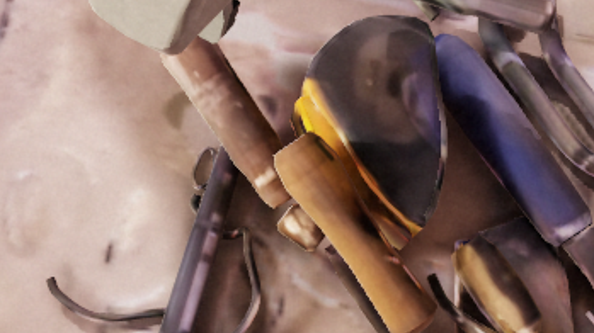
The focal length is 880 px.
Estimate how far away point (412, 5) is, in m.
0.560
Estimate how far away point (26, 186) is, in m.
0.480
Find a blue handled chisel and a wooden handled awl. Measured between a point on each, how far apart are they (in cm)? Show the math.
Blue handled chisel: pixel (494, 141), depth ~ 50.4 cm
Wooden handled awl: pixel (302, 170), depth ~ 44.4 cm
Difference across the image ~ 10.8 cm
Depth difference = 50.4 - 44.4 = 6.0 cm
Distance = sqrt(difference across the image**2 + depth difference**2) = sqrt(10.8**2 + 6.0**2) = 12.4 cm
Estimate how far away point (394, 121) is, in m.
0.480
